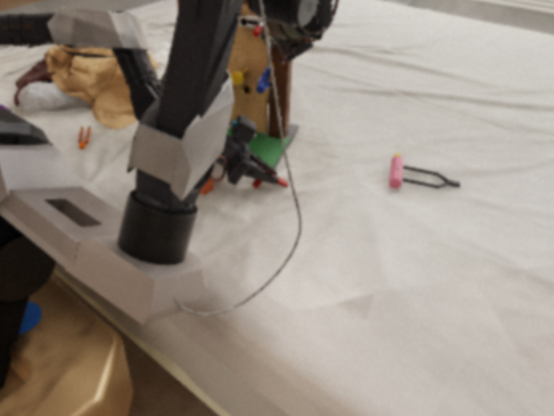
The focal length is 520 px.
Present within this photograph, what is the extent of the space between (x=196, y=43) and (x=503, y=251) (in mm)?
594

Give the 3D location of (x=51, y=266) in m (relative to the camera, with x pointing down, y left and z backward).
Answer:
(0.096, 0.366, -0.811)

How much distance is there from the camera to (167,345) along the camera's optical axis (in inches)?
35.76

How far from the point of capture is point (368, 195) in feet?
3.117

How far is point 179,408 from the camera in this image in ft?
3.428

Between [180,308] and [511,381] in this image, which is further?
[511,381]

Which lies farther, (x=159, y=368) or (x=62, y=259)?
(x=159, y=368)

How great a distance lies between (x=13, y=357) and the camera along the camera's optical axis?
2.699ft

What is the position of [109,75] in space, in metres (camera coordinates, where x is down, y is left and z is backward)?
(-0.312, 0.398, -1.193)

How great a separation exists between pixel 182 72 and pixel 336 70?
93.1 centimetres

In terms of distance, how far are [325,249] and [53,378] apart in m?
0.471

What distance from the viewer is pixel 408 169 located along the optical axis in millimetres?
1044

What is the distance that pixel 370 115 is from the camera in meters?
1.210

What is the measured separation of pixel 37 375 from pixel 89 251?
330 millimetres

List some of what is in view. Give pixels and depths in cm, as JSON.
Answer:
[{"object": "pink cylinder", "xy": [397, 168], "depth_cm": 100.3}, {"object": "dark brown cloth", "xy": [35, 74], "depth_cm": 126.6}]

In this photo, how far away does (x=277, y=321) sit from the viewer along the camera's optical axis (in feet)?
2.362

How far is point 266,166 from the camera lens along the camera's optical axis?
96.2cm

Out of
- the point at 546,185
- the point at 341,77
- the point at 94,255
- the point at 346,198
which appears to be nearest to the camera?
the point at 94,255
